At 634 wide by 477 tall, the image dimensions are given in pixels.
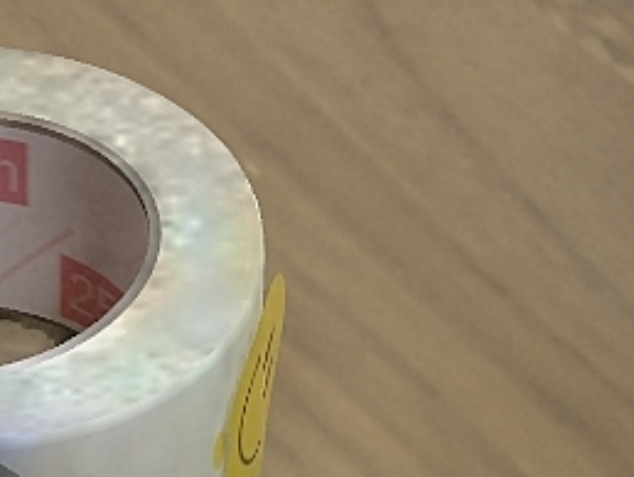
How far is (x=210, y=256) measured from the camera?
1.963 ft

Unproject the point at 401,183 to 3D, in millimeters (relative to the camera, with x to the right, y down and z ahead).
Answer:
(10, -6, 654)

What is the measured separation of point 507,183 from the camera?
0.654 metres

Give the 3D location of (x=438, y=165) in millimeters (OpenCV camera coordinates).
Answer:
(14, -8, 657)

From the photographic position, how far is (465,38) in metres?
0.675

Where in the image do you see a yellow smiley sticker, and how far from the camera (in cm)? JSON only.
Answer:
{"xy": [249, 387], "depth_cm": 59.7}

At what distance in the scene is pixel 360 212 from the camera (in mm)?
650

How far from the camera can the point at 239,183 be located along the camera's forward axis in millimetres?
608

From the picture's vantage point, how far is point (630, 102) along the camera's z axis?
667 millimetres

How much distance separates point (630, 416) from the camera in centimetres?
62.3

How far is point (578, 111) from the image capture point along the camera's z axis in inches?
26.18
